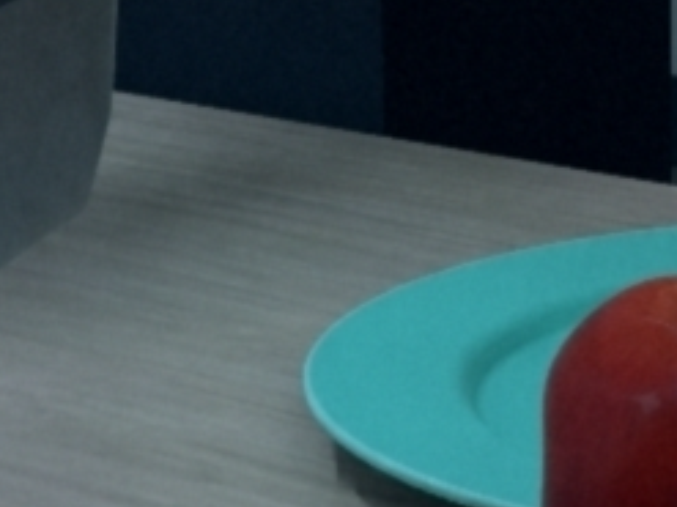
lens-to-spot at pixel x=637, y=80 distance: 119 cm
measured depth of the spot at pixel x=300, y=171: 97 cm
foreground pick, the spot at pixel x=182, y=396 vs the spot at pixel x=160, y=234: the spot at pixel x=182, y=396
